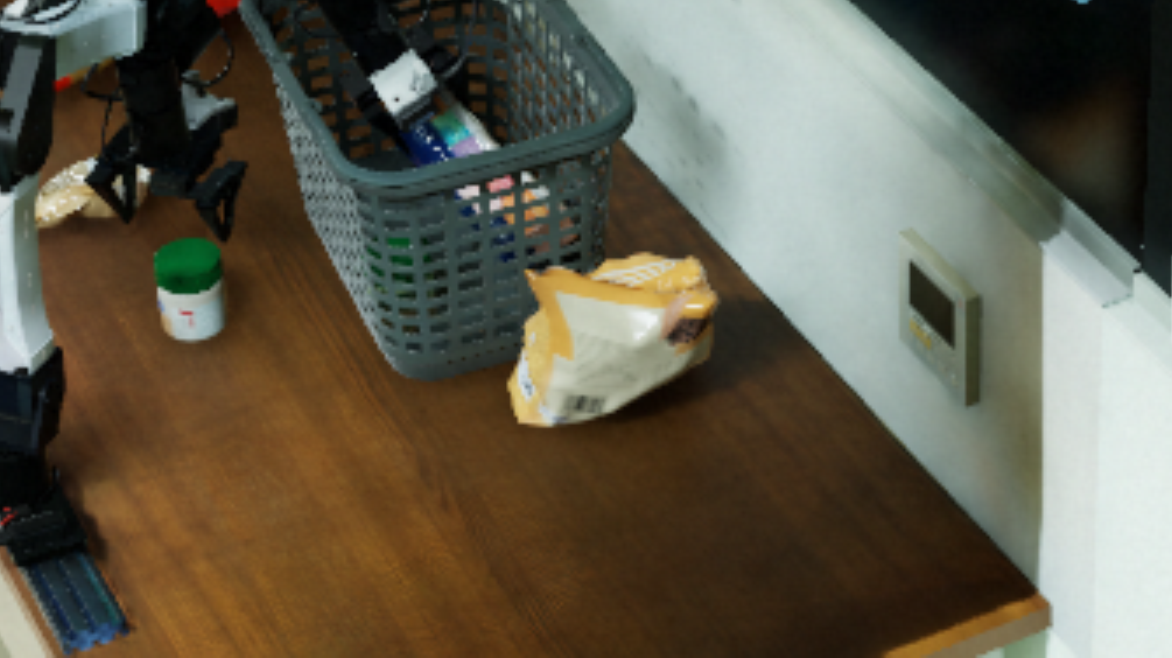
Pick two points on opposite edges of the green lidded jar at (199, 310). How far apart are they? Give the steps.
Actual span ≈ 6.6 cm
Edge pixels: (161, 317), (226, 306)
Apparent span = √((226 - 161)² + (317 - 306)²) = 66 px
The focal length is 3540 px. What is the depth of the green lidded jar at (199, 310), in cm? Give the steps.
Distance from the camera = focal length · actual span / apparent span = 3540 · 6.6 / 66 = 354.0 cm
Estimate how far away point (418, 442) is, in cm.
338.8
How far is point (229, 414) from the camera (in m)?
3.441
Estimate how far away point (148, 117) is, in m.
3.383
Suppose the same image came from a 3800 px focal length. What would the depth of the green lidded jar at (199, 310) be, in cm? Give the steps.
Distance from the camera = focal length · actual span / apparent span = 3800 · 6.6 / 66 = 380.0 cm
